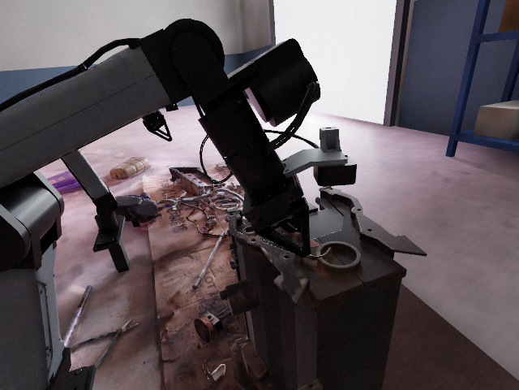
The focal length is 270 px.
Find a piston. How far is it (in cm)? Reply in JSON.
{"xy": [210, 327], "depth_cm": 70.2}
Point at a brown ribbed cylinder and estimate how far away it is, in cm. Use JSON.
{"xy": [121, 171], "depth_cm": 196.5}
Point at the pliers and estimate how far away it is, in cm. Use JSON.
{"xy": [121, 331], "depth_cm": 78.1}
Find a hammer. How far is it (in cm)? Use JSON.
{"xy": [79, 311], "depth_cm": 84.3}
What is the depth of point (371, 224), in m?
0.415
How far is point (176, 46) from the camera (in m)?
0.222
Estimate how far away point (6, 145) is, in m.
0.230
